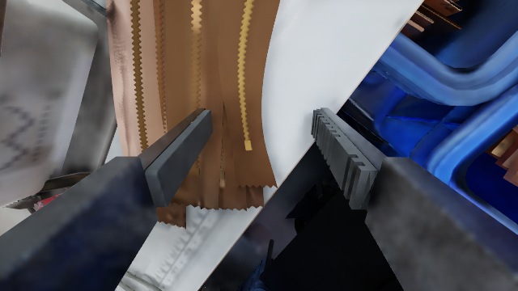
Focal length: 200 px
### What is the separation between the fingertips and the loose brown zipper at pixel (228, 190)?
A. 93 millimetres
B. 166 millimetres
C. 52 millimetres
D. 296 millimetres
C

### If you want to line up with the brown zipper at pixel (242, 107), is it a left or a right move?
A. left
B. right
A

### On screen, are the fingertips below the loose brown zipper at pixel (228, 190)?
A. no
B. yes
A

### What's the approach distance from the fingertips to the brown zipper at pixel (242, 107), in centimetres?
1.1 centimetres.

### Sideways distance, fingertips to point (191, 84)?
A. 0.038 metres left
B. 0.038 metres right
A

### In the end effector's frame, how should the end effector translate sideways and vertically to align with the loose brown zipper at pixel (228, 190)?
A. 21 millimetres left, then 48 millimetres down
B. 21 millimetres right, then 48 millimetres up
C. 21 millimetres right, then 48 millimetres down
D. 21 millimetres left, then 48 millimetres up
A

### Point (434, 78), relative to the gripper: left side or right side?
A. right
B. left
A

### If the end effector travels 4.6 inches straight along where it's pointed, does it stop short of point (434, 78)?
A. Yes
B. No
B

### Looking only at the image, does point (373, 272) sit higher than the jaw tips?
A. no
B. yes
A

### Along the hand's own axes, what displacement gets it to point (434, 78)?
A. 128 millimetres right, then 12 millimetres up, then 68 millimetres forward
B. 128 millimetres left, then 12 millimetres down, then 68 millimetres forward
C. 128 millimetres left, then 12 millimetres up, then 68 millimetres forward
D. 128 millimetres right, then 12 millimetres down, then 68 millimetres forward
A

